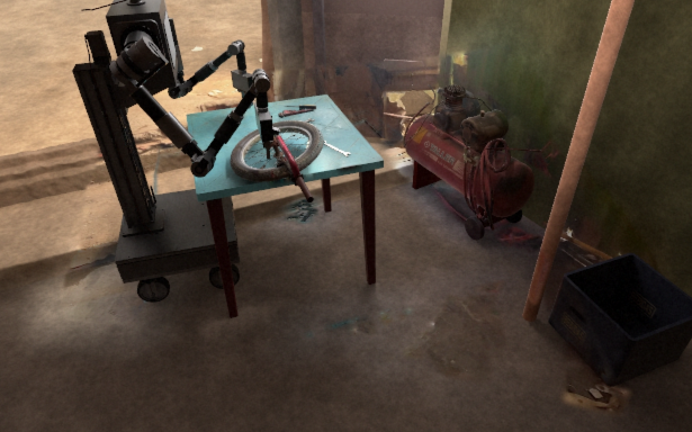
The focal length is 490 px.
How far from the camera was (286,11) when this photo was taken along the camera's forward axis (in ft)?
10.092

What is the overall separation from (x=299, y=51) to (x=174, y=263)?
67.16 inches

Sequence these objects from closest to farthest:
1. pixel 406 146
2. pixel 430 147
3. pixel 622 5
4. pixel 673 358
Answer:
pixel 622 5 < pixel 673 358 < pixel 430 147 < pixel 406 146

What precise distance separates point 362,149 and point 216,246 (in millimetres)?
779

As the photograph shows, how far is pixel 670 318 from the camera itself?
2187 mm

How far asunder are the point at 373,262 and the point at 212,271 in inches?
31.92

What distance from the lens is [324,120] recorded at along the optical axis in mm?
2442

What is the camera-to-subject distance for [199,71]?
236.6cm

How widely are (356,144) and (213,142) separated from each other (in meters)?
0.711

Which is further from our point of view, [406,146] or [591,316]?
[406,146]

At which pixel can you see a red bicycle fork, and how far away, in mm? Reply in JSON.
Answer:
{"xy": [286, 152], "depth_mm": 1946}

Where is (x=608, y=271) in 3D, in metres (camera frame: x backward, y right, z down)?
(-2.307, 1.227, 0.260)

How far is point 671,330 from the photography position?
1969mm

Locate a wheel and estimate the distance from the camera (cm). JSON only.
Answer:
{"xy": [236, 164], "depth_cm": 203.0}

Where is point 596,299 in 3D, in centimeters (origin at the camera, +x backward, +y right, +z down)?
(-242.2, 123.3, 41.2)

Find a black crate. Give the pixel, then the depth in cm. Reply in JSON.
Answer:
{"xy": [594, 320], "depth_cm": 206.7}

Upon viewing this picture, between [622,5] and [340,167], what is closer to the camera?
[622,5]

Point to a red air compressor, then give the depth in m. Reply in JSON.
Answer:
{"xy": [478, 173], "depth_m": 2.677}

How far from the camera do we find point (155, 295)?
243.6cm

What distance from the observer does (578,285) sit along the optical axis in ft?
7.479

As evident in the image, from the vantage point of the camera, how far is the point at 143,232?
2339mm
